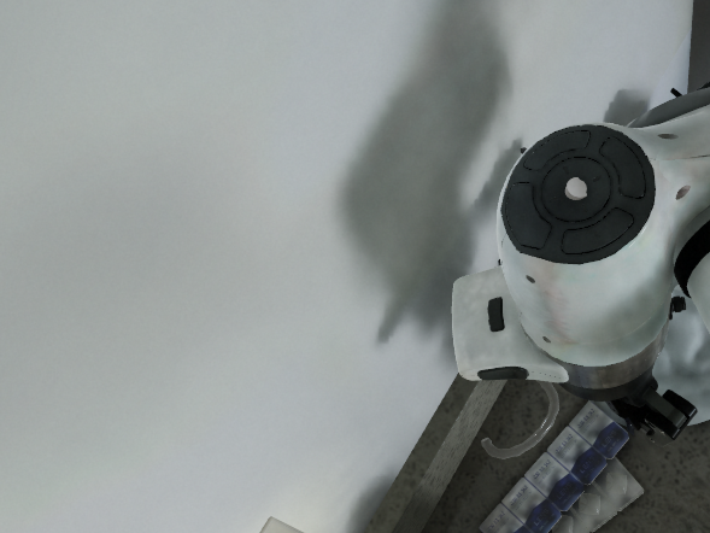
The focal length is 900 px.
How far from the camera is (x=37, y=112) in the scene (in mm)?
290

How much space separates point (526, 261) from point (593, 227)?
1.43 inches

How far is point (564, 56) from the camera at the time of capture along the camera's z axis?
651 mm

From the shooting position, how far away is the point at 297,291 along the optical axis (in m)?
0.476

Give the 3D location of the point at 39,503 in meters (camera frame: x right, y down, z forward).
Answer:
(-0.128, 0.096, 0.376)

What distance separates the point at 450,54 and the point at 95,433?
0.275m

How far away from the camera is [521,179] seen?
0.422 metres

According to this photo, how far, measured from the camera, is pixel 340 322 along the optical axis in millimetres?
534

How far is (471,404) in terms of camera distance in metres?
0.758

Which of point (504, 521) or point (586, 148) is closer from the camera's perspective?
point (586, 148)

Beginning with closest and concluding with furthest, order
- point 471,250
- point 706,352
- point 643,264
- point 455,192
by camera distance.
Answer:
point 643,264
point 455,192
point 471,250
point 706,352

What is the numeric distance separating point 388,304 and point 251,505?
0.486 ft

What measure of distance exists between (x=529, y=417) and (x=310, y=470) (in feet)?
0.930

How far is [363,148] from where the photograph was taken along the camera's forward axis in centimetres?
46.9

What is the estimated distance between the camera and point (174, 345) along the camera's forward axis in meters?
0.406

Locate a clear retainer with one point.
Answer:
(544, 429)

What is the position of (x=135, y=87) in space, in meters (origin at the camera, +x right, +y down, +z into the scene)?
(-0.077, -0.063, 0.320)

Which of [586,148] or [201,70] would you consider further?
[586,148]
